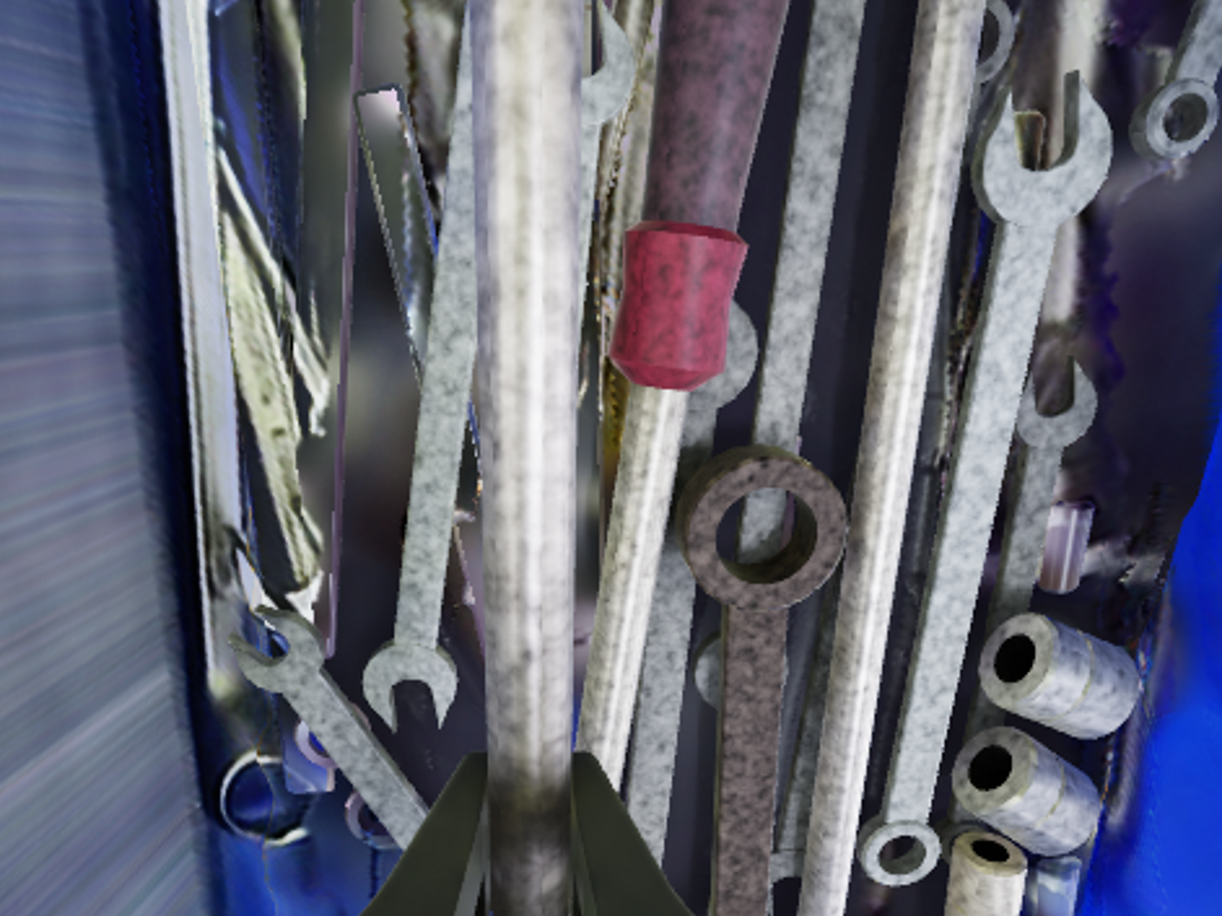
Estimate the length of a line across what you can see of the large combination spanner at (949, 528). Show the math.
Physical span ≈ 17.8 cm
Opposite edges: (865, 871), (1038, 171)
Apparent span = √((1038 - 865)² + (871 - 171)²) = 721 px
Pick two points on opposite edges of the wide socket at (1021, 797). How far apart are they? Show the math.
Physical span ≈ 2.3 cm
Opposite edges: (1000, 829), (1052, 752)
Apparent span = √((1052 - 1000)² + (829 - 752)²) = 93 px
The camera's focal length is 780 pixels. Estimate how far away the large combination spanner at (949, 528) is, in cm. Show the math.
Depth = focal length · physical span / apparent span = 780 · 17.8 / 721 = 19.3 cm
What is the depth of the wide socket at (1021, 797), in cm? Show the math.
Depth = focal length · physical span / apparent span = 780 · 2.3 / 93 = 19.3 cm
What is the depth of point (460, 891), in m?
0.072
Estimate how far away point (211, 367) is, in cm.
19.1
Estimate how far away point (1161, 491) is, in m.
0.204
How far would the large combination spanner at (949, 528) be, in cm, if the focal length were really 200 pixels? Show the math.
Depth = focal length · physical span / apparent span = 200 · 17.8 / 721 = 4.9 cm
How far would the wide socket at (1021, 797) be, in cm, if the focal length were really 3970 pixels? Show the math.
Depth = focal length · physical span / apparent span = 3970 · 2.3 / 93 = 98.2 cm
